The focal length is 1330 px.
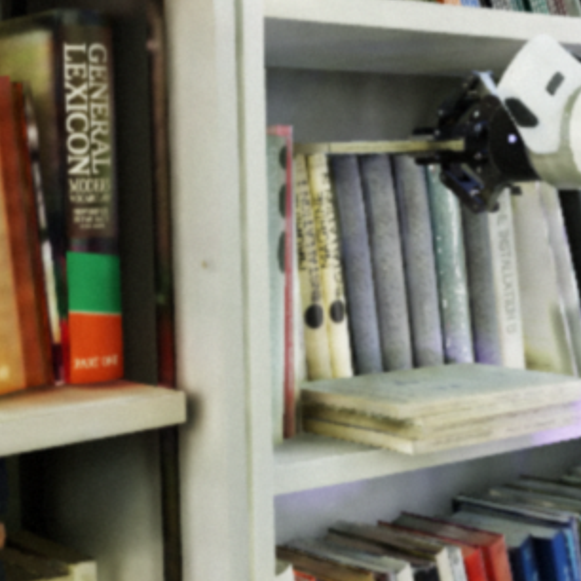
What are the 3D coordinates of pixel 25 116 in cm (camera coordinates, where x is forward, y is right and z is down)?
(104.5, -20.8, -13.6)

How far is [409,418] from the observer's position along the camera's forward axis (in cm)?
112.5

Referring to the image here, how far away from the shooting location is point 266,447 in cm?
102.2

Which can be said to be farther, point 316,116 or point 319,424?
point 316,116

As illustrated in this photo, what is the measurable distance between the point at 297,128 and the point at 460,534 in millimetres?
486

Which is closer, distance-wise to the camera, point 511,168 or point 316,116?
point 511,168

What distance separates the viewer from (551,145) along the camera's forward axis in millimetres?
1053

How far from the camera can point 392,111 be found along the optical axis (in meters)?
1.545

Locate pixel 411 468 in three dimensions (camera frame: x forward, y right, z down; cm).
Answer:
(116.5, 10.5, 15.5)

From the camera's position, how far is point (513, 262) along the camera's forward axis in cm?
144.0

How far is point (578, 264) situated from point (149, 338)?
56.4 centimetres

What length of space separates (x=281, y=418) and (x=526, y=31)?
0.428 meters

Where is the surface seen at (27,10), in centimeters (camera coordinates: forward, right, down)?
(119.4, -23.6, -25.1)

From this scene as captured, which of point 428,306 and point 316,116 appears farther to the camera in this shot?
point 316,116

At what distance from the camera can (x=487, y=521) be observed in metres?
1.548

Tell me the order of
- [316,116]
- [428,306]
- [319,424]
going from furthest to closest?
[316,116] → [428,306] → [319,424]

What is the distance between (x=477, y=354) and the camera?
1408 millimetres

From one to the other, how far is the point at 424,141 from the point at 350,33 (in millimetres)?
126

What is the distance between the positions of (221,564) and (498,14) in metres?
0.558

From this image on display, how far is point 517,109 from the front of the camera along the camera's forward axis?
105.2 cm

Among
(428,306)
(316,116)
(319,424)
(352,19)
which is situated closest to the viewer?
(352,19)

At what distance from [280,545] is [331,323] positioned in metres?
0.300

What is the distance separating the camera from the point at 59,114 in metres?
1.060
